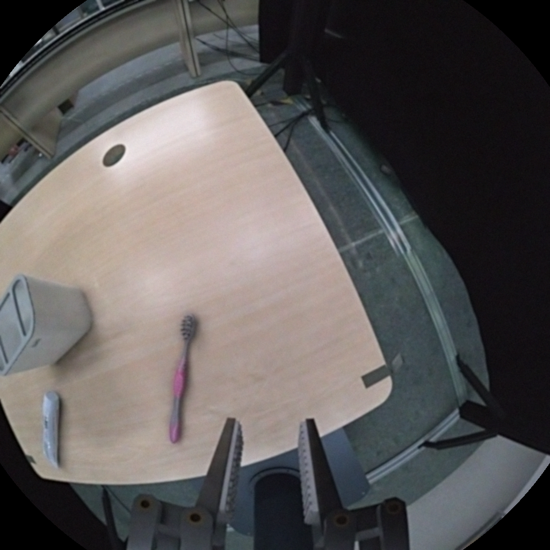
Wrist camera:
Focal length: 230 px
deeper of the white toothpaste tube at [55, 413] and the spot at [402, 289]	The spot at [402, 289].
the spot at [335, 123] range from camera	100.7 centimeters.
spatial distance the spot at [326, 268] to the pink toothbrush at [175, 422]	27.3 centimeters.
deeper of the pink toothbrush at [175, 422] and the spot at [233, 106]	The spot at [233, 106].
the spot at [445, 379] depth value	84.3 centimeters.
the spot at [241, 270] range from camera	27.0 centimeters.
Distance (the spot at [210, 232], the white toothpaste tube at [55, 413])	39.9 centimeters.
